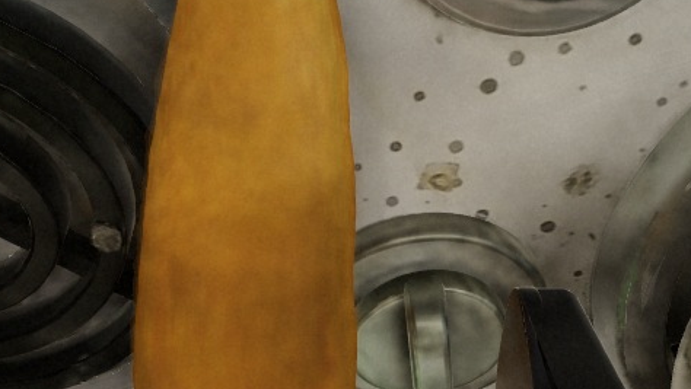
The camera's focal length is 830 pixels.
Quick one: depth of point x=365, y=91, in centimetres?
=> 15cm
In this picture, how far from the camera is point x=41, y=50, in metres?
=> 0.13m
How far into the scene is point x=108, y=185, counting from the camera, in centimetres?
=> 14cm
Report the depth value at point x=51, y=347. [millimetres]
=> 174mm
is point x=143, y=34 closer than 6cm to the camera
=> No
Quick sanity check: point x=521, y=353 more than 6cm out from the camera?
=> Yes
